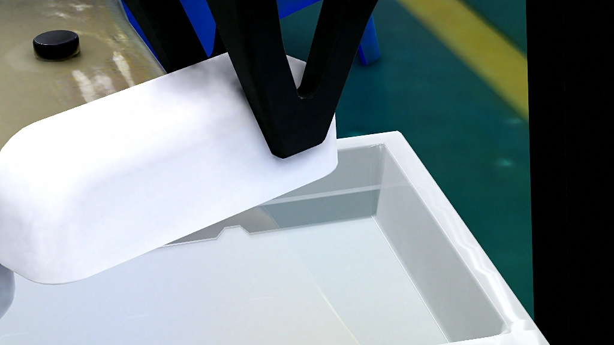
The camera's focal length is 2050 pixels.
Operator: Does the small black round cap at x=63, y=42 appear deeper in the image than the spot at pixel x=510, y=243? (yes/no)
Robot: no
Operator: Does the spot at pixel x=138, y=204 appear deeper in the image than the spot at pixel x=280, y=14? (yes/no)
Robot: no
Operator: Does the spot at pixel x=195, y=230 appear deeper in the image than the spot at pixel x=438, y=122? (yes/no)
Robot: no
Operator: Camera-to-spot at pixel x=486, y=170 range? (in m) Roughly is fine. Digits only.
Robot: 2.3
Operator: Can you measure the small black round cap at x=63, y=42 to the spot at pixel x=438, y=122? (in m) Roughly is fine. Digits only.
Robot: 1.8
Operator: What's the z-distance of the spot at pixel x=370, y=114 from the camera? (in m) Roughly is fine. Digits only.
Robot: 2.5
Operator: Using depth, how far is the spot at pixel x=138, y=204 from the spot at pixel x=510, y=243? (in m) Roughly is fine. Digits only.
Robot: 1.7
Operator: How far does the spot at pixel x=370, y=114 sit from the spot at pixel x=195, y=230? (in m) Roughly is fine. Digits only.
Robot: 2.0
